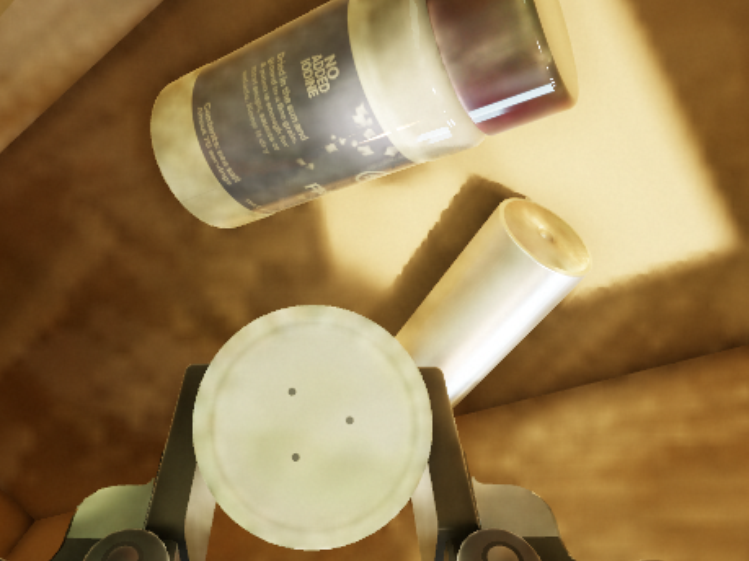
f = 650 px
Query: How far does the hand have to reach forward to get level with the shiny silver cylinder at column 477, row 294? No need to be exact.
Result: 5 cm
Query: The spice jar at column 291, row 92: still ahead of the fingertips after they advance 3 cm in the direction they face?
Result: yes
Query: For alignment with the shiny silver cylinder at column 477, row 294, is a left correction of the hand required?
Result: no
